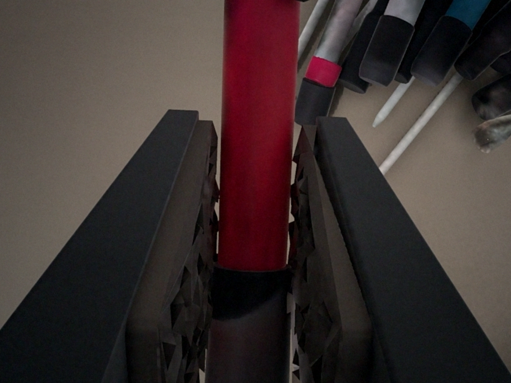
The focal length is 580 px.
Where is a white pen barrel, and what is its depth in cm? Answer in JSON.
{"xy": [372, 64], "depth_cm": 17.0}
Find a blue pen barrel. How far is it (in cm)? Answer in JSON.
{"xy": [433, 52], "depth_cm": 17.2}
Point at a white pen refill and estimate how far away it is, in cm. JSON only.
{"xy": [384, 170], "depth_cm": 18.8}
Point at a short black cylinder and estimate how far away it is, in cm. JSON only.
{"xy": [488, 98], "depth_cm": 18.1}
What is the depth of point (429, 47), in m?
0.173
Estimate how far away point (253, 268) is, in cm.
7.5
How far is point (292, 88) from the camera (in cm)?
7.5
